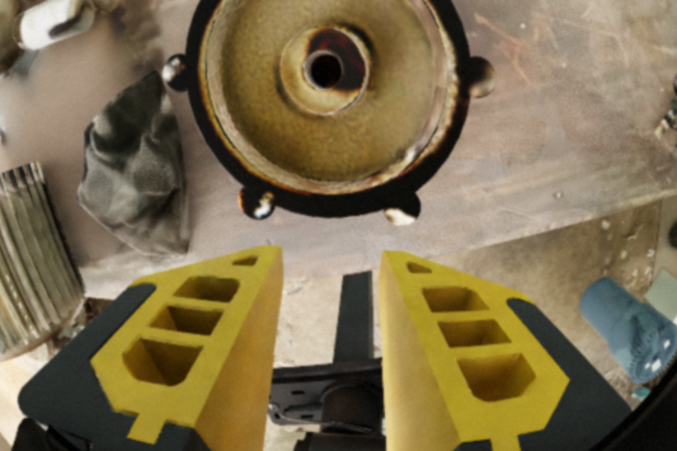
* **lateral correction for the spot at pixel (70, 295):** Left
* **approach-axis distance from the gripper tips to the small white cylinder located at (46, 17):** 233 mm
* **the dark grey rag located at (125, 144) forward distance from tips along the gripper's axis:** 173 mm
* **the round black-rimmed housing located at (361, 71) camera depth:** 221 mm
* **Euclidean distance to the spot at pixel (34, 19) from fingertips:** 370 mm
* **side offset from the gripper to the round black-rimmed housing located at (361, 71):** Right by 14 mm
